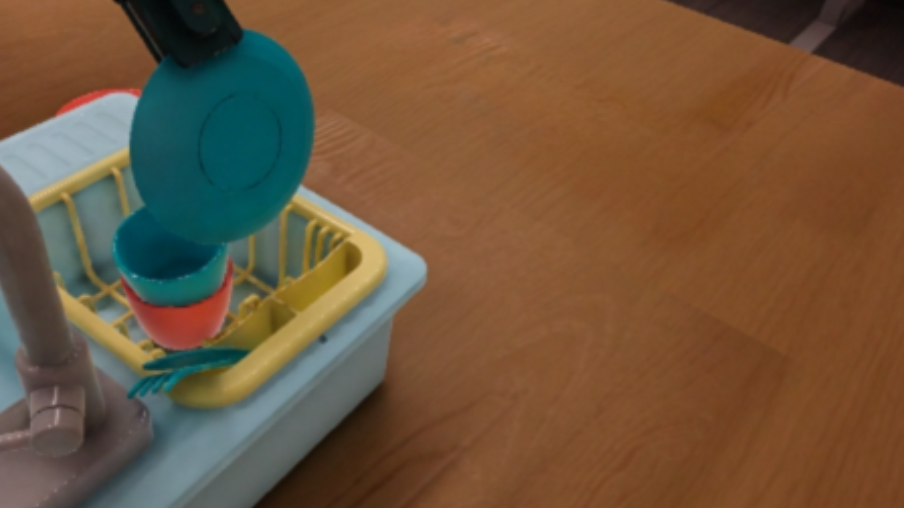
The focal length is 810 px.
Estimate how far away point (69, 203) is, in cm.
45.4
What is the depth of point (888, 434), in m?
0.51
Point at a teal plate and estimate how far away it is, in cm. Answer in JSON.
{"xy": [203, 181], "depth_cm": 35.2}
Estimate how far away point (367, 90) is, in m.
0.77
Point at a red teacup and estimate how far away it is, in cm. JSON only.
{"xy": [174, 334], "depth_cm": 43.2}
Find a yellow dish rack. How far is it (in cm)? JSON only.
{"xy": [274, 320], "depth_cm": 41.1}
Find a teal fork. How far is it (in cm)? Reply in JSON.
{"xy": [164, 379], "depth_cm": 33.3}
